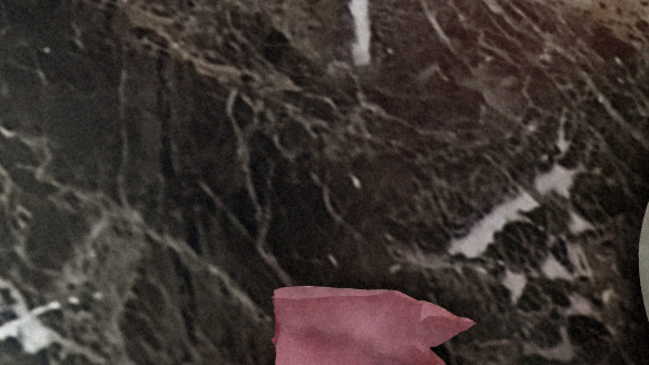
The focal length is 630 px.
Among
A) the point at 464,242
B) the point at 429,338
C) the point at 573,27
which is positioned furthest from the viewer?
the point at 573,27

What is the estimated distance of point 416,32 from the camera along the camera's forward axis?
0.169 m

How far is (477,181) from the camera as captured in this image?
156mm

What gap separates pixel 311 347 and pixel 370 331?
0.013m

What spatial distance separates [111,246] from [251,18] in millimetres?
69

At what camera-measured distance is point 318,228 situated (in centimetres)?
14.9

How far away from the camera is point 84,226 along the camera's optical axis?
14.4 cm

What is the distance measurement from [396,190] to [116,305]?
7.0 centimetres

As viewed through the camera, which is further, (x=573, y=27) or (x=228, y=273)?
(x=573, y=27)

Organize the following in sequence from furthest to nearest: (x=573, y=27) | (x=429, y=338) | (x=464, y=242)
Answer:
(x=573, y=27), (x=464, y=242), (x=429, y=338)

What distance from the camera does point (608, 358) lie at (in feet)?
0.474

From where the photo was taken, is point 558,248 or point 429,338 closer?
point 429,338

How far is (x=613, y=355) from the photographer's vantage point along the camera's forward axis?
145 millimetres

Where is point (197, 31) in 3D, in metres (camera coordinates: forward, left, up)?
(0.164, 0.033, 0.039)

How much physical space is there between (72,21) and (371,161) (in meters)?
0.085

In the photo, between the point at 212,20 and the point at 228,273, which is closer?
the point at 228,273

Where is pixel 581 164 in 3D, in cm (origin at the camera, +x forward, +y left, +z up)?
(16.0, -6.5, 0.5)

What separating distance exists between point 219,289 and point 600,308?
89mm

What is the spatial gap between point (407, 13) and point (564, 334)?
91 mm

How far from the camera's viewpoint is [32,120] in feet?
0.497

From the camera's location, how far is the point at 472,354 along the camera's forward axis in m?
0.142

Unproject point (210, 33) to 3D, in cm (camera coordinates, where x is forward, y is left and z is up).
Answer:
(16.4, 3.0, 3.9)

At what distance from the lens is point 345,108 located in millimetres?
160
